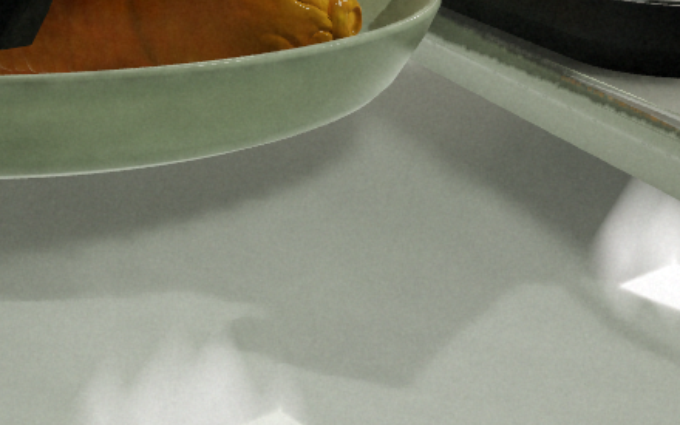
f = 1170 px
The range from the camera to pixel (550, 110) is 25.2cm.
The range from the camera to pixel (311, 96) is 22.5cm.
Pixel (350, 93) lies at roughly 23.7cm from the camera.
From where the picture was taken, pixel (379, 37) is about 23.0cm away.
